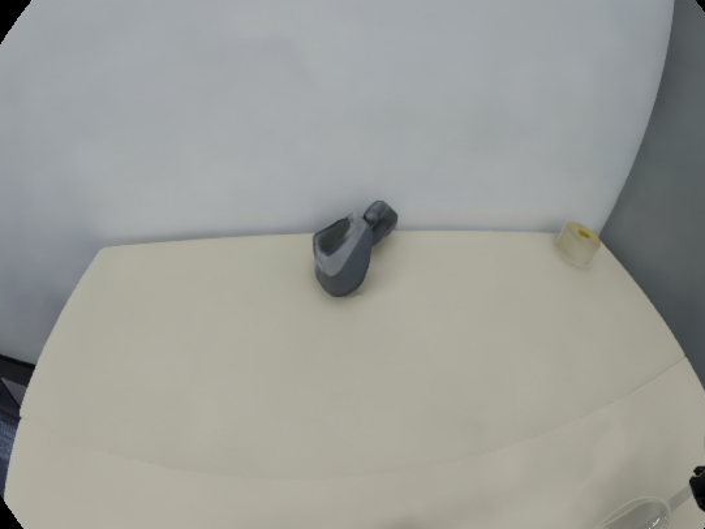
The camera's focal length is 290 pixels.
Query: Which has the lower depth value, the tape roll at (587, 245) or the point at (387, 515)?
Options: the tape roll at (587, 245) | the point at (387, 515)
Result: the point at (387, 515)
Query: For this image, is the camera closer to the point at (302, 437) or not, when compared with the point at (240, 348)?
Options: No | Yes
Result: Yes
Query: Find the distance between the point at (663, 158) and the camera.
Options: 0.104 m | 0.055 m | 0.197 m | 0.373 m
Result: 0.373 m
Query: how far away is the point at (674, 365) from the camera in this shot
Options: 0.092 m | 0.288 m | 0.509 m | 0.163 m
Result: 0.288 m
